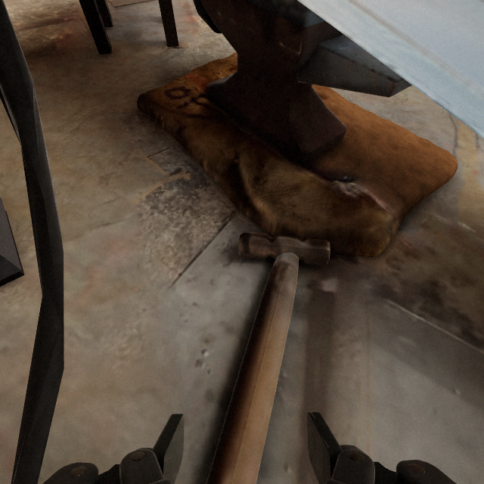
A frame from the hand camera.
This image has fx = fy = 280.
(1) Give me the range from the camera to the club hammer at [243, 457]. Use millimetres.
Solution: The distance from the camera to the club hammer is 209 mm.
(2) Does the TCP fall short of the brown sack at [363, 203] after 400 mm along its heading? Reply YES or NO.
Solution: NO
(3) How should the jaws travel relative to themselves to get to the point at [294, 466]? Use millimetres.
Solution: For the tool tip to get to the point at [294, 466], move it 41 mm right, 73 mm down and 91 mm forward.
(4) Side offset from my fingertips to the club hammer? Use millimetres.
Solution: The arm's lateral step to align the jaws with the club hammer is 1 mm left.
